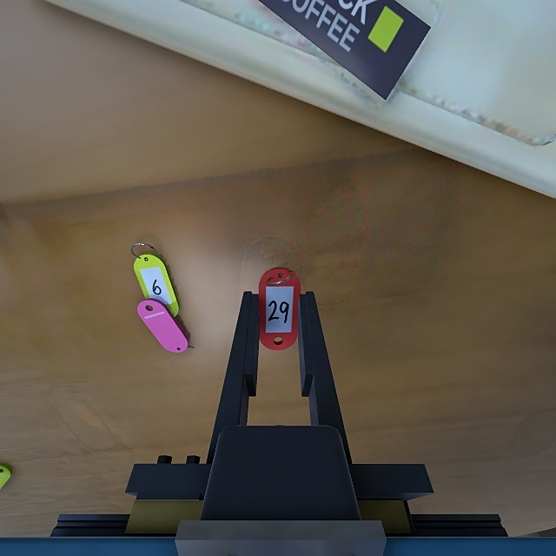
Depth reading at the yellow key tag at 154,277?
17.1 centimetres
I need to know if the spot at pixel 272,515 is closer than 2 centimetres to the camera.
nope
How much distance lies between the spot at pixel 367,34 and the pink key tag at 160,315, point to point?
19.2 centimetres
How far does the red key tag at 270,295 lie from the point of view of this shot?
12.7 centimetres
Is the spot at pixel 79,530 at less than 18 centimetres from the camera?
yep
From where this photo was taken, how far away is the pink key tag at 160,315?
17.8 centimetres
